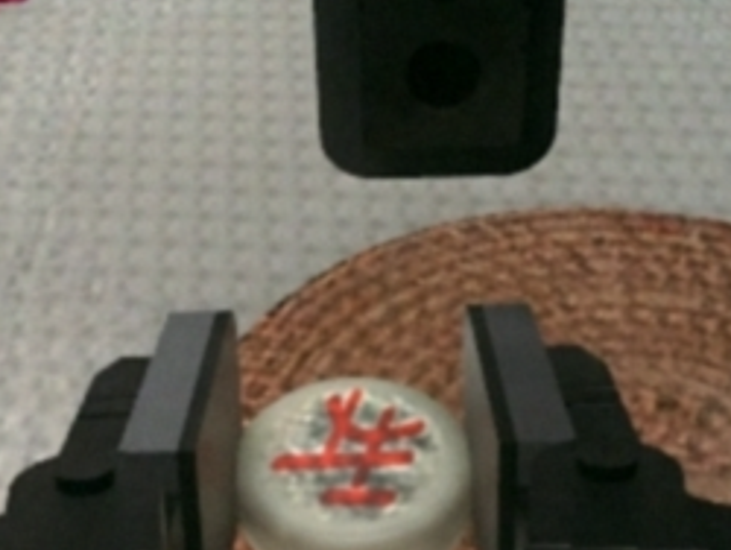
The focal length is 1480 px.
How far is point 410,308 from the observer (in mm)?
299

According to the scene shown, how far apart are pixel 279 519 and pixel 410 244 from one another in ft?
0.558

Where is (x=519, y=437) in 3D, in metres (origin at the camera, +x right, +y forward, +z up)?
(0.013, 0.125, -0.014)

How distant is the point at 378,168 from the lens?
141 mm

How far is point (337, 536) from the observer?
0.487 ft

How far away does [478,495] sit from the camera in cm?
14.7

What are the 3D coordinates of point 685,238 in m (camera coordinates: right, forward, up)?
(0.068, 0.317, 0.008)

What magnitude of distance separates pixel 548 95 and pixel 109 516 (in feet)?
0.183

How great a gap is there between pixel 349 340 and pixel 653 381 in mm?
59

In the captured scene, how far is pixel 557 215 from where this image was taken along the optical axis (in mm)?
325

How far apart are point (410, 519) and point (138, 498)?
4.3 cm

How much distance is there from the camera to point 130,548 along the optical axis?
107 mm

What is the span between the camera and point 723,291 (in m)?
0.301

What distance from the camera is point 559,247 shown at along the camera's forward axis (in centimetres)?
31.5

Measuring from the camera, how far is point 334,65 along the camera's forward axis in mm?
134

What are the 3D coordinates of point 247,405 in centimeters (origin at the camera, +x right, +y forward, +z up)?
(-2.2, 27.5, -2.4)
